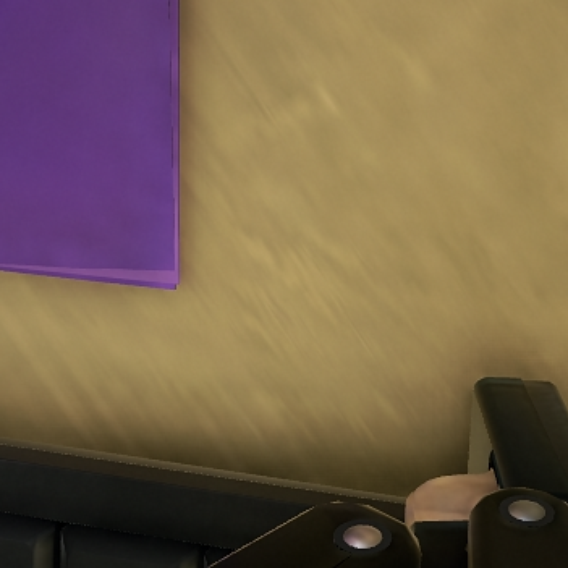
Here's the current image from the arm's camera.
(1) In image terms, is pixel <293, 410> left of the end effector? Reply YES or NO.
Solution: YES.
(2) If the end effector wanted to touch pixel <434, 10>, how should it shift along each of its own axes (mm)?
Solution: Move 12 millimeters left, 61 millimeters up and 9 millimeters forward.
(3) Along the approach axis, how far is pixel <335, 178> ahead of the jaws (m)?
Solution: 0.012 meters in the pointing direction.
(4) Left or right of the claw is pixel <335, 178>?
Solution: Left, judging by the image.
